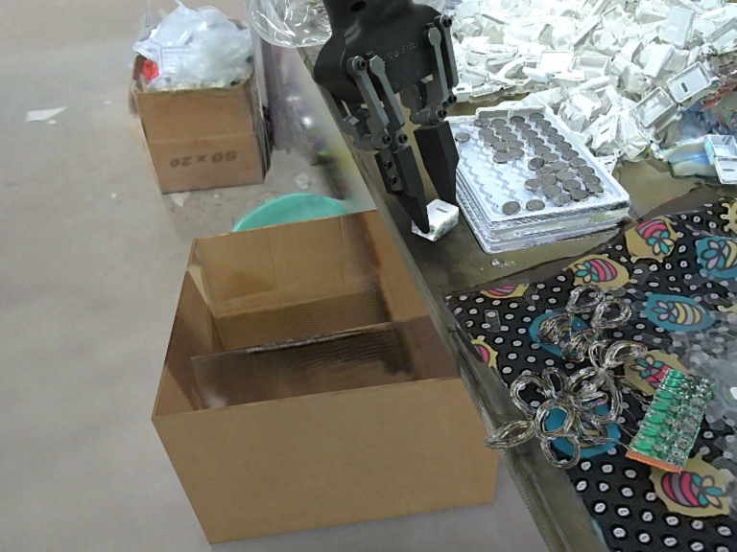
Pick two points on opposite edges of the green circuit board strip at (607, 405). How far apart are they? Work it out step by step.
Physical size ≈ 8.6 cm
Edges: (511, 400), (704, 410)
Size in pixels = √((704 - 511)² + (410 - 400)²) = 193 px
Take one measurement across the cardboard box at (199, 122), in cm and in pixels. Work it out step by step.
Physical size ≈ 43.3 cm
Edges: (185, 22), (209, 189)
Size in pixels = √((209 - 185)² + (189 - 22)²) = 169 px
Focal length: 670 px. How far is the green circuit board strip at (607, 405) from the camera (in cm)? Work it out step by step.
Distance from the camera = focal length × physical size / size in pixels = 670 × 8.6 / 193 = 29.9 cm
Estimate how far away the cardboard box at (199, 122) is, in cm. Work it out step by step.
Distance from the camera = focal length × physical size / size in pixels = 670 × 43.3 / 169 = 171.7 cm
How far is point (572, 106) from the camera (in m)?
0.517
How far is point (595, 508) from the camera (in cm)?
28.5
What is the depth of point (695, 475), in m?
0.295
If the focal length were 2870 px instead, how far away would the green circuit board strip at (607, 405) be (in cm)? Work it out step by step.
Distance from the camera = focal length × physical size / size in pixels = 2870 × 8.6 / 193 = 127.9 cm
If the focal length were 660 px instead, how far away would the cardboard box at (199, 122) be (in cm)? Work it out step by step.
Distance from the camera = focal length × physical size / size in pixels = 660 × 43.3 / 169 = 169.1 cm
